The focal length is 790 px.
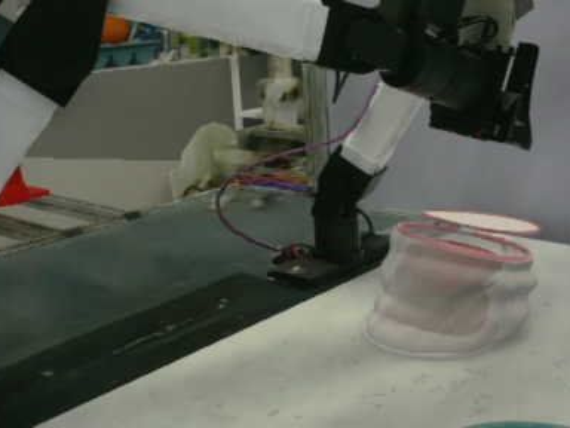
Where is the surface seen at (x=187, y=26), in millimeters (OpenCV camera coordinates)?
(-78, -152, 642)

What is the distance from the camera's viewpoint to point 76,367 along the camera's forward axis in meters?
0.823

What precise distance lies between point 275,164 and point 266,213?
0.547 meters

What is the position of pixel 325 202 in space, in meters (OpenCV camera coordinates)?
(0.053, -0.015, 1.030)

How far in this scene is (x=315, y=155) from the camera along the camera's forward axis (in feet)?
4.736

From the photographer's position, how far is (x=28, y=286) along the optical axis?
1.084 metres

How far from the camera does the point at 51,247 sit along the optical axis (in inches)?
49.54

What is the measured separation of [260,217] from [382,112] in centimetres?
43.0

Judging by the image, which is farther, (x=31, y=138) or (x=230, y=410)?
(x=230, y=410)

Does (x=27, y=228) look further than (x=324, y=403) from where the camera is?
Yes

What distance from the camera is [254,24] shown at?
656mm

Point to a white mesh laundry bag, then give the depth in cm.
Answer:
(420, 292), 80.3 cm

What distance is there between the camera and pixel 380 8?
2.407 ft

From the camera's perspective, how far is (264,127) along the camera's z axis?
78.08 inches

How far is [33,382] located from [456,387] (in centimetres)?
41.4

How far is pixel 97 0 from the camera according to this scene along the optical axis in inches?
23.44

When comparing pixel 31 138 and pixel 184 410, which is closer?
pixel 31 138

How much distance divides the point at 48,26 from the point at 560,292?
0.662 metres
